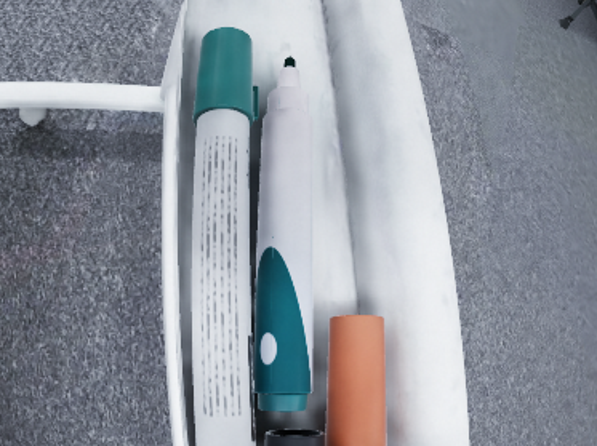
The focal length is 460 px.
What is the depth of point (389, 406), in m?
0.149
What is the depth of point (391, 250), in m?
0.150
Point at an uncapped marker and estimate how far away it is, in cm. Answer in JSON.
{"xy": [292, 384], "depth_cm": 12.5}
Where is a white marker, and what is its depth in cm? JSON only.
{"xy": [223, 349], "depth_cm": 11.9}
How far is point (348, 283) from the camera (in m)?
0.158
